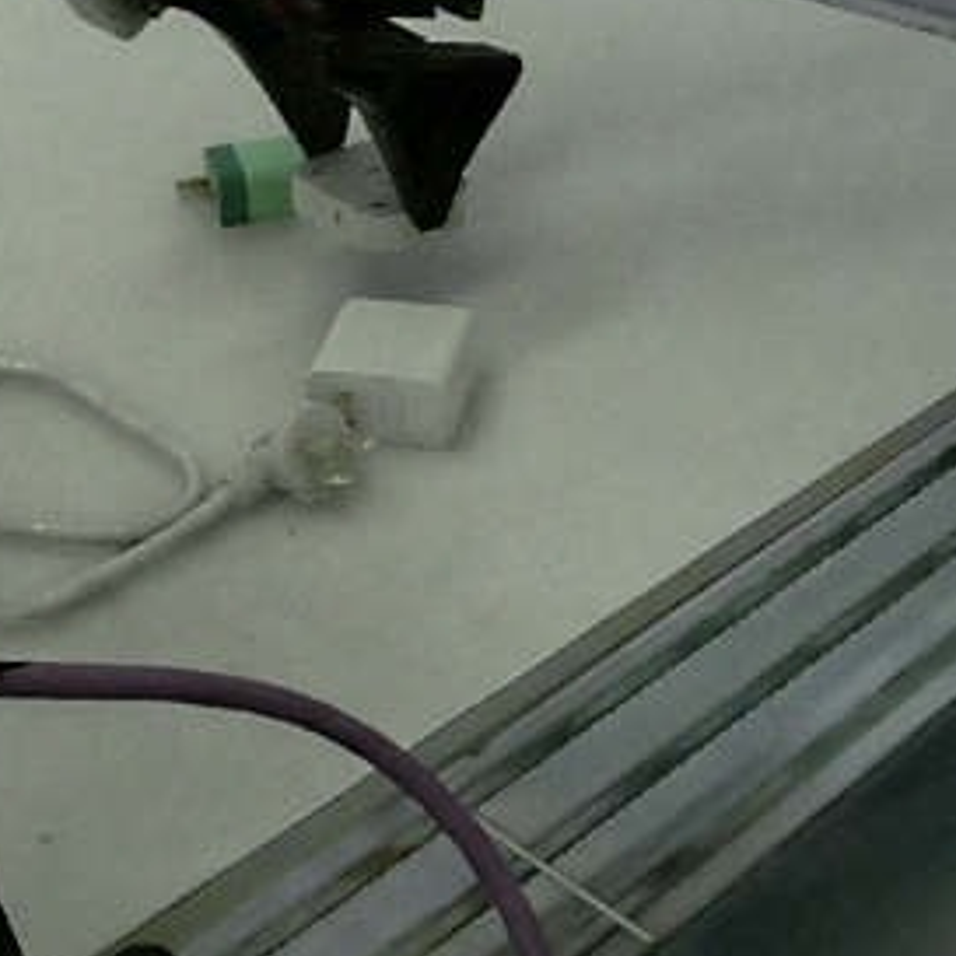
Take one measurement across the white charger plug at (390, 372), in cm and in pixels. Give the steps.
Physical size ≈ 6.4 cm
Endpoints: (312, 364), (472, 382)
Size in pixels = sqrt((472 - 312)^2 + (382 - 364)^2) = 161 px
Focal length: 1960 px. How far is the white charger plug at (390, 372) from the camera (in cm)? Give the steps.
Depth = focal length * physical size / size in pixels = 1960 * 6.4 / 161 = 77.9 cm
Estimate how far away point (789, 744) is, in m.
0.582
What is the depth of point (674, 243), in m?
0.865
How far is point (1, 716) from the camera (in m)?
0.612
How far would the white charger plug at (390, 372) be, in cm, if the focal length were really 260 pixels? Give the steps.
Depth = focal length * physical size / size in pixels = 260 * 6.4 / 161 = 10.3 cm
